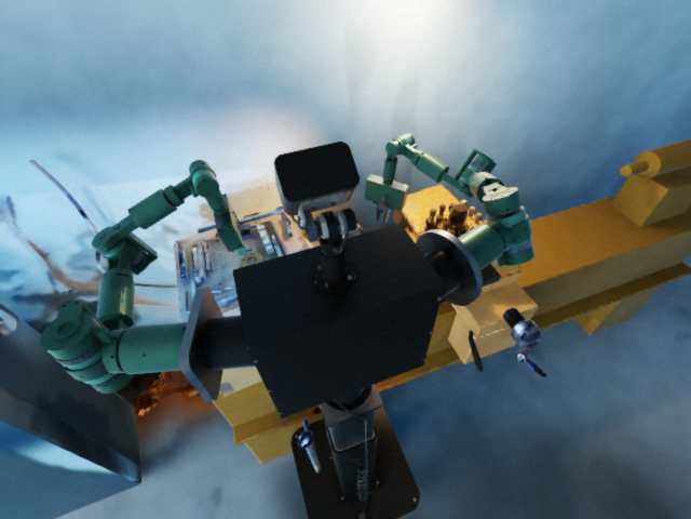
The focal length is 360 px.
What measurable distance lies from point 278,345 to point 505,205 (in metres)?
0.54

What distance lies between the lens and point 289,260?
2.045 ft

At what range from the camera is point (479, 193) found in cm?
87.9

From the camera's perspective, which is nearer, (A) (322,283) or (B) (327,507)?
(A) (322,283)

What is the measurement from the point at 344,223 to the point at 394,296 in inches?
5.82

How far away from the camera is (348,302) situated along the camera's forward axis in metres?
0.56

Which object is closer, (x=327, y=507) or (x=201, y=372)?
(x=201, y=372)

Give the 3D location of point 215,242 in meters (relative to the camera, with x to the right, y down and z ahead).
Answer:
(-0.452, -0.058, 1.235)

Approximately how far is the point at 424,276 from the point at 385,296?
7.8 centimetres

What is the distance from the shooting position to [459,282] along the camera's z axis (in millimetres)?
687

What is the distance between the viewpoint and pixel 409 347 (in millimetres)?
691

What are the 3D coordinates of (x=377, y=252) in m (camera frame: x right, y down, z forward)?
(0.056, -0.012, 0.627)

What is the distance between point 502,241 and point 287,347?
18.97 inches

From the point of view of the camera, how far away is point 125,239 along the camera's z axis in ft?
2.85

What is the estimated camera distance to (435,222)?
1.33 meters

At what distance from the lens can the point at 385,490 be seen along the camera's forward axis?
4.922 ft

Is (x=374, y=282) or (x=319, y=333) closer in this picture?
(x=319, y=333)
